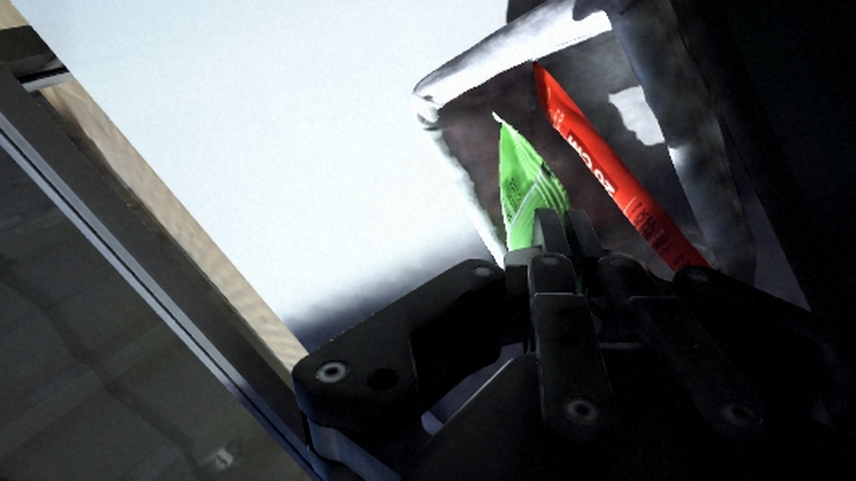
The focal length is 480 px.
In gripper-forward terms, how far away is the red packet near x=658, y=235 from the tips? Answer: ~8.0 cm.
distance left right from fingers to the red packet near x=658, y=235? Answer: Right by 7.2 cm.
